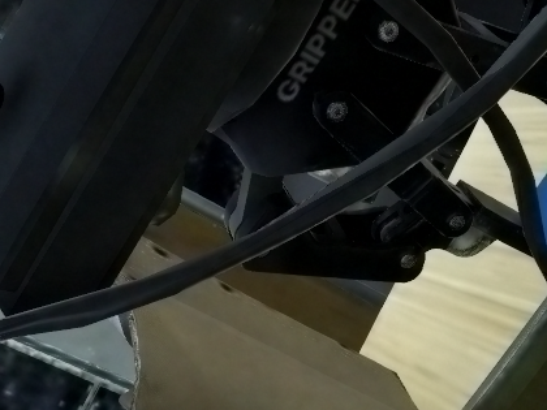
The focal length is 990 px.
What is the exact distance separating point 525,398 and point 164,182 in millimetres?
233

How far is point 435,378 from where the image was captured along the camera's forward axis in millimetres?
631

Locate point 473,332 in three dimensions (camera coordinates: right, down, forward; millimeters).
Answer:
(126, 81, 617)

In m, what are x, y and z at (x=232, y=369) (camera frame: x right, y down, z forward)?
(-0.013, 0.053, 0.320)

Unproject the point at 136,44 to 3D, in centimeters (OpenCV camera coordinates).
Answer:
(-2.2, -2.6, 16.8)

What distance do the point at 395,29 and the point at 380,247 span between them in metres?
0.070

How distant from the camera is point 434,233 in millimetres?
309

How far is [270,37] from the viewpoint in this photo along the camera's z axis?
0.238 m

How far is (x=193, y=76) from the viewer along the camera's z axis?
0.573 ft

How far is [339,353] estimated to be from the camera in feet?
1.239

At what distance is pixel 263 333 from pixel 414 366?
0.326 metres

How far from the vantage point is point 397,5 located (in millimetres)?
161

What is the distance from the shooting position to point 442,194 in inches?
11.65

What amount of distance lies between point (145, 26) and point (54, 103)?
2.1 centimetres

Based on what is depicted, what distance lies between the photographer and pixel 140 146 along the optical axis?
0.583ft

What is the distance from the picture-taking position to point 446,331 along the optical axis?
2.130 feet

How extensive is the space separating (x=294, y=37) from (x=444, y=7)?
0.179 feet

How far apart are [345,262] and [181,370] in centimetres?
5.9
